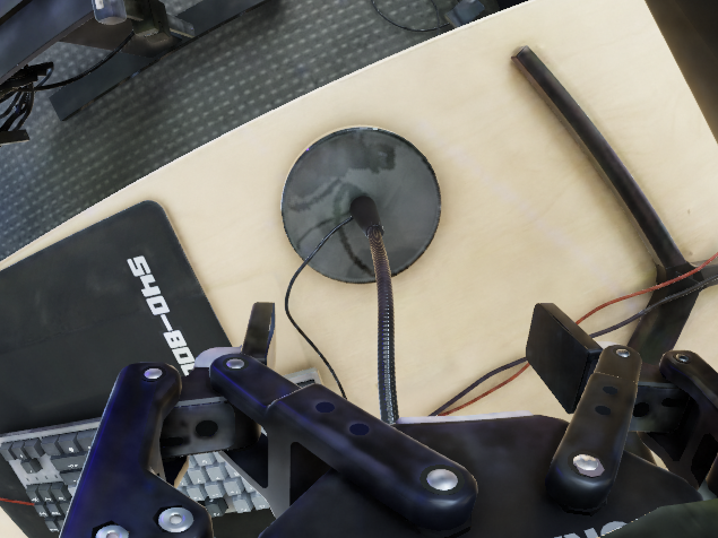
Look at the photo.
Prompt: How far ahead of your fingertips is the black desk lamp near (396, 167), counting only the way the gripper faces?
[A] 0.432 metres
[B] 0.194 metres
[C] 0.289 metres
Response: [B]

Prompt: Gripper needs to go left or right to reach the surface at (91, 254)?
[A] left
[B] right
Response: [A]

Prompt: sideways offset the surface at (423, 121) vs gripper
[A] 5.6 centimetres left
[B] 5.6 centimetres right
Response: [B]

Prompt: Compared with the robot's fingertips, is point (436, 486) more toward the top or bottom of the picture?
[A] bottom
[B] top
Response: [A]

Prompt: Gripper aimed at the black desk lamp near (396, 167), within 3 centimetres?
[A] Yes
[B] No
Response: [B]

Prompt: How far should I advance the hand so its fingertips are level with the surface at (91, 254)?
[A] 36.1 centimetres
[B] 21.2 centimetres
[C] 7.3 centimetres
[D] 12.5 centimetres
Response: [B]

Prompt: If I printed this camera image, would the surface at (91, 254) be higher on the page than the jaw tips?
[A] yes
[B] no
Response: [A]

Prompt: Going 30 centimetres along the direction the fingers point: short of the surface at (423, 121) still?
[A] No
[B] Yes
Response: [A]

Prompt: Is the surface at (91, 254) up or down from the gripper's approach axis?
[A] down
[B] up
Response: [A]

